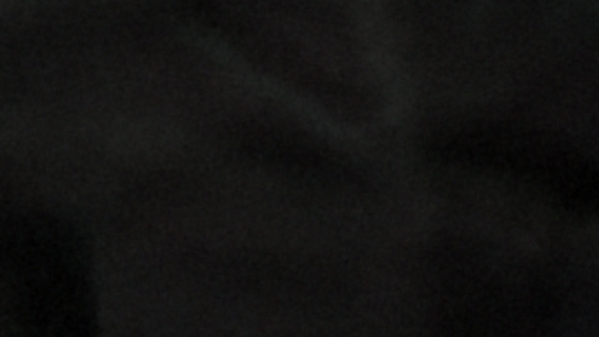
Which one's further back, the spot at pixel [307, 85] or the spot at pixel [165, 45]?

The spot at pixel [307, 85].

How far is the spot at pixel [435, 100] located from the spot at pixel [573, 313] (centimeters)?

6.5 cm.

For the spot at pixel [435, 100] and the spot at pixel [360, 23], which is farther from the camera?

The spot at pixel [435, 100].

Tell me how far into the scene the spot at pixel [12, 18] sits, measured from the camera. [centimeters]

8.6 cm.

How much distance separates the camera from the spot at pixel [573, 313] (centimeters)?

15.7 cm.

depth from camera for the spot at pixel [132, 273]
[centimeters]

13.8 cm.

